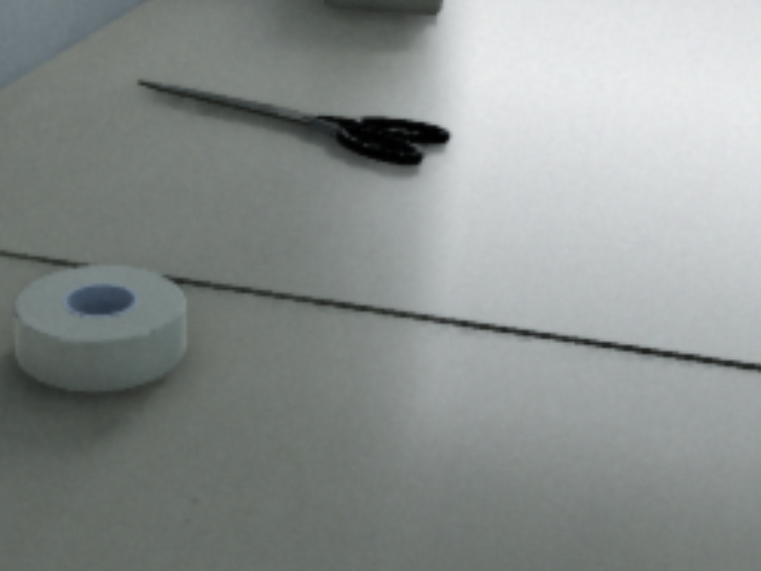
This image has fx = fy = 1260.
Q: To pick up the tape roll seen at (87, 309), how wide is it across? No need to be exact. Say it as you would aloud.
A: seven centimetres
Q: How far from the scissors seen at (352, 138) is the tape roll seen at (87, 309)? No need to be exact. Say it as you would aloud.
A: twenty-eight centimetres
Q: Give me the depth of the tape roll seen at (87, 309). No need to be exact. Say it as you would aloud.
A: fifty-eight centimetres
